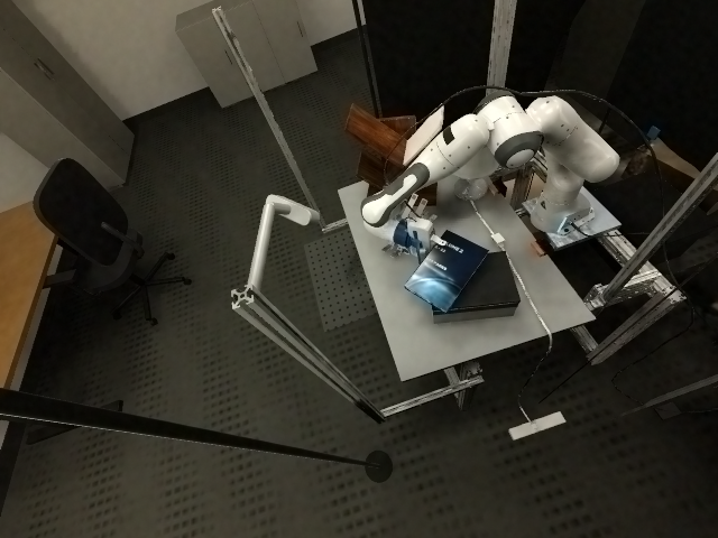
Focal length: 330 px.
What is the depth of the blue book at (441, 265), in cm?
102.4
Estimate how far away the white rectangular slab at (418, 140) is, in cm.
110.9
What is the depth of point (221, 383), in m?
2.09
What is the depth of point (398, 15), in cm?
117.7
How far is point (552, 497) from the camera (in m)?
1.46
